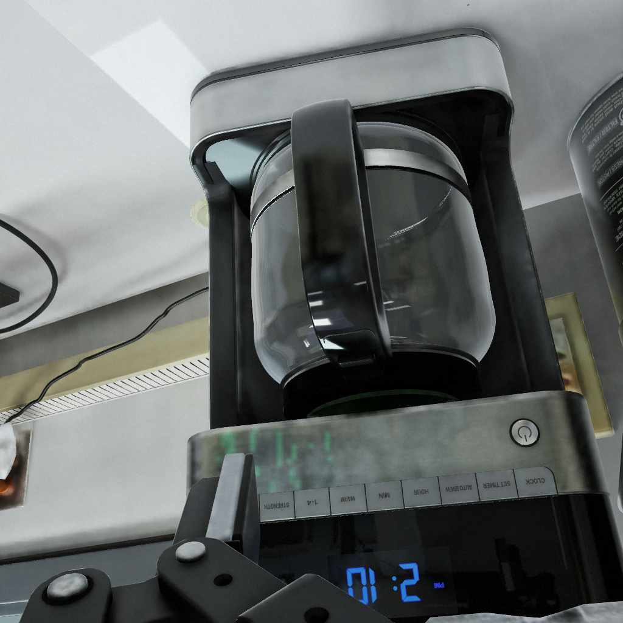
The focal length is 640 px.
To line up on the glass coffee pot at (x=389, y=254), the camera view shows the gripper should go up.
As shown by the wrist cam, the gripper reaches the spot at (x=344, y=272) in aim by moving up.
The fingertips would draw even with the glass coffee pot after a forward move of 19cm.
